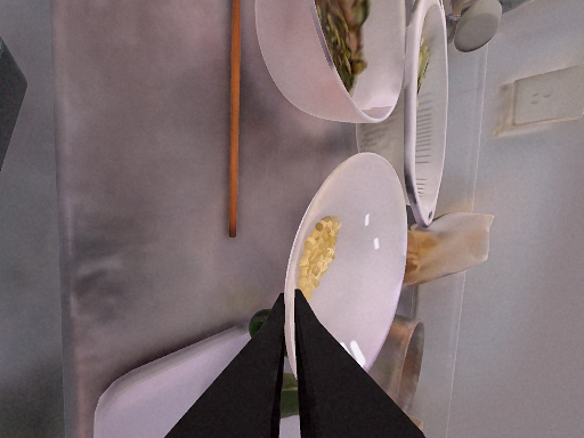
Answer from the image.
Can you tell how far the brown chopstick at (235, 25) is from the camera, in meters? 0.163 metres.
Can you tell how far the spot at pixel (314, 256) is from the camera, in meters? 0.159 metres.
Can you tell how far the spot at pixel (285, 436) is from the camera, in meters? 0.241 metres.
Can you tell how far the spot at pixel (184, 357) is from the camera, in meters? 0.148 metres.
